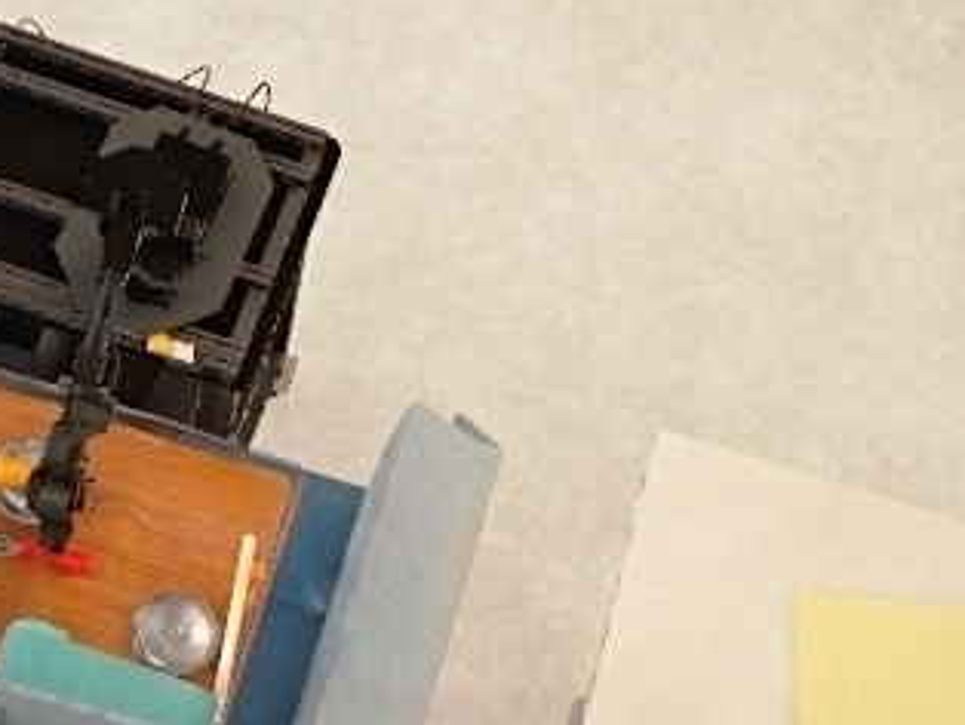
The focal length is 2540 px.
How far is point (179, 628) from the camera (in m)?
2.659
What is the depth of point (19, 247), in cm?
290.6
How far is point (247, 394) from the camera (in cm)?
339.4
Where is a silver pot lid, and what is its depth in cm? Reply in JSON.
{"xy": [185, 640], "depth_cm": 266.3}
